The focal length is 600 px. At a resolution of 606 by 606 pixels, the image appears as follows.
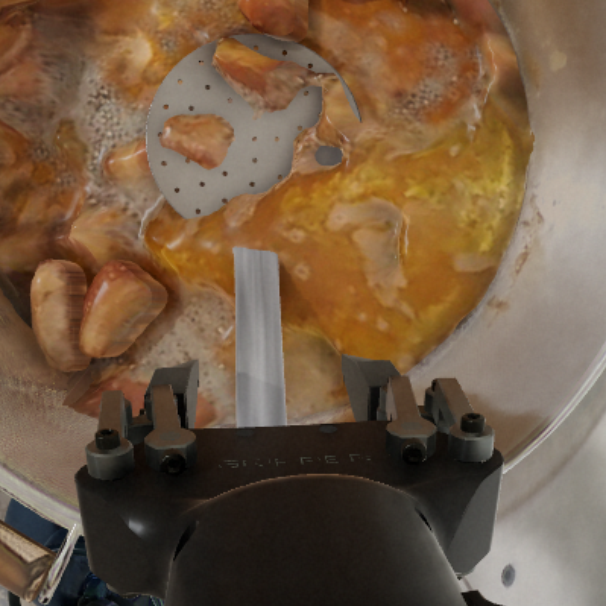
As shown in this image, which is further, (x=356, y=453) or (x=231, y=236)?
(x=231, y=236)

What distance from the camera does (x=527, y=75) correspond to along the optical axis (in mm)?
307

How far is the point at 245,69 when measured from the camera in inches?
11.07

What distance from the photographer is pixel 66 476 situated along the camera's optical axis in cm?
23.2

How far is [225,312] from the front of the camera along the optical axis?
312 millimetres

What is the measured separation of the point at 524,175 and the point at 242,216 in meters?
0.164

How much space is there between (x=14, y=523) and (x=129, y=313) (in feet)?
2.221

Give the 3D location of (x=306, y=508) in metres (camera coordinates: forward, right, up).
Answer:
(0.083, 0.001, -0.030)

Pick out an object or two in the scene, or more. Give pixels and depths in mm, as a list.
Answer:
- slotted skimmer [193, 79]: 288 mm

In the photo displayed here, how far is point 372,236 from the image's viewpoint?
30.5 centimetres

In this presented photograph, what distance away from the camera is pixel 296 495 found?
0.284 feet

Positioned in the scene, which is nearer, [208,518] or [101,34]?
[208,518]

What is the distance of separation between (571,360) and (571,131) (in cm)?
12.3

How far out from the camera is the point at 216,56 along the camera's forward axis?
276 millimetres

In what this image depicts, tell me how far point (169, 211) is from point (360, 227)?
9.7 centimetres

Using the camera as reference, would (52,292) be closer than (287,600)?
No

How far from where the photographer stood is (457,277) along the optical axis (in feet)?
1.022

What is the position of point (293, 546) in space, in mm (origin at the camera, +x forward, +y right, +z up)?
(74, -1, -32)
